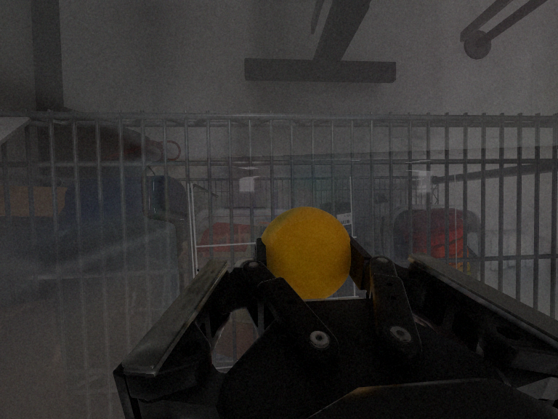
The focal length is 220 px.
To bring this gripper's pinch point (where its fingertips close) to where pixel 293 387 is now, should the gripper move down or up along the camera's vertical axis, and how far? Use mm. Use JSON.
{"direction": "down", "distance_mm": 19}

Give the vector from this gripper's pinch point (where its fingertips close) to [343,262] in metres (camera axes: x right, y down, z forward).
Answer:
(0.022, 0.005, -0.030)

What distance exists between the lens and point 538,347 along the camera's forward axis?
0.227 feet

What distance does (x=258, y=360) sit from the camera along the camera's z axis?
68 millimetres

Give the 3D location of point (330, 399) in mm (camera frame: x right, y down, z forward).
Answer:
(13, 49, 57)

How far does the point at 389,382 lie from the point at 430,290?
2.86 inches

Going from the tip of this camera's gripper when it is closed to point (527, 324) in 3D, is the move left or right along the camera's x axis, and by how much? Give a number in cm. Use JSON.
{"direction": "right", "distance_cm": 6.4}

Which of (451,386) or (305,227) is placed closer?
(451,386)

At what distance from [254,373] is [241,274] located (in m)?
0.058

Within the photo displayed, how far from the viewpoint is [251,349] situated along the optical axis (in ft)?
0.239

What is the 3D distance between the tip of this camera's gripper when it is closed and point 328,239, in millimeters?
37

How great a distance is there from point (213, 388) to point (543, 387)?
4.03 inches

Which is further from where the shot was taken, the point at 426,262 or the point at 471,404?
the point at 426,262

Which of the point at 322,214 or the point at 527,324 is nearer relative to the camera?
the point at 527,324

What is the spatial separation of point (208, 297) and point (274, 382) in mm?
44

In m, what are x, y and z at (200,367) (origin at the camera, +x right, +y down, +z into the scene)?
(-0.023, 0.047, 0.066)

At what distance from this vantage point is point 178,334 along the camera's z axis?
73 millimetres

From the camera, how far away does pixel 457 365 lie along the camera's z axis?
66 millimetres

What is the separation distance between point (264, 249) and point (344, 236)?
0.052m

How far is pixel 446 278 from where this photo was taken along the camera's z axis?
0.333 ft

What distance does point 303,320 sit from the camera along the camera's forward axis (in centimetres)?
7.5

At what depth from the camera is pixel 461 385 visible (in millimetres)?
36

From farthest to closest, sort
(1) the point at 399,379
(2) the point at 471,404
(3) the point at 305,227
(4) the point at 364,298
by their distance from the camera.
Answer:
(3) the point at 305,227 → (4) the point at 364,298 → (1) the point at 399,379 → (2) the point at 471,404

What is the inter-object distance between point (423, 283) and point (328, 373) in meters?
0.078

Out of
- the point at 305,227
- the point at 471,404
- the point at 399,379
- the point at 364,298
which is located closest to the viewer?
the point at 471,404

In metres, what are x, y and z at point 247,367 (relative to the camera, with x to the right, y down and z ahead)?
(-0.009, 0.047, 0.066)

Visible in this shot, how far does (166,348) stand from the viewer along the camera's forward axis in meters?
0.067
